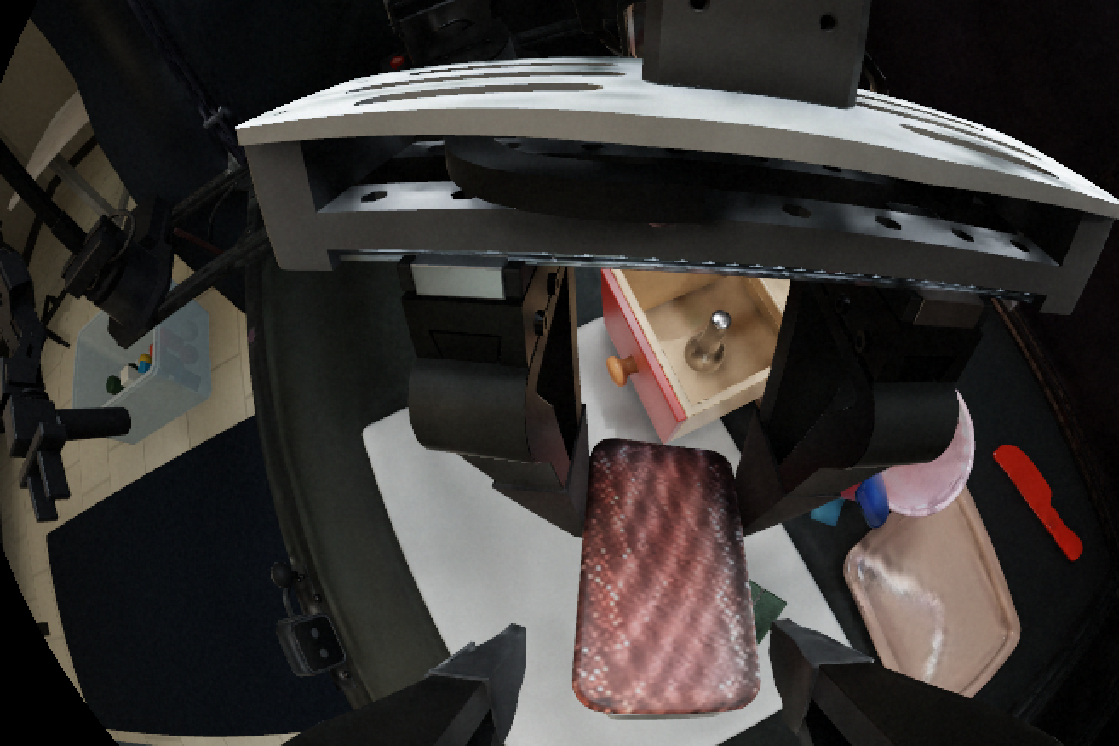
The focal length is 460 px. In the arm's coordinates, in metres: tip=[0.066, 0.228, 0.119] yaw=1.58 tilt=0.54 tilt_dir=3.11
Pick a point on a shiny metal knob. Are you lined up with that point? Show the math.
Shiny metal knob: pixel (699, 355)
Spot straight below the gripper: (643, 615)
Offset right in the image ≈ 0.054 m
Offset up in the image ≈ 0.149 m
Image right, in the arm's axes = (cos(yaw), sin(yaw)) = (cos(1.58), sin(1.58)) = (-0.009, 1.000)
Image up, in the arm's axes = (-sin(yaw), cos(yaw)) = (-1.000, -0.009)
Move = offset right × image right + offset up × image up = 0.054 × (-0.009, 1.000) + 0.149 × (-1.000, -0.009) = (-0.149, 0.053) m
Target = tip + move = (0.066, 0.228) + (-0.149, 0.053) = (-0.083, 0.281) m
Distance to move = √((-0.149)² + 0.053²) = 0.158 m
Lined up (within 0.02 m)? 0.158 ≥ 0.02, so no
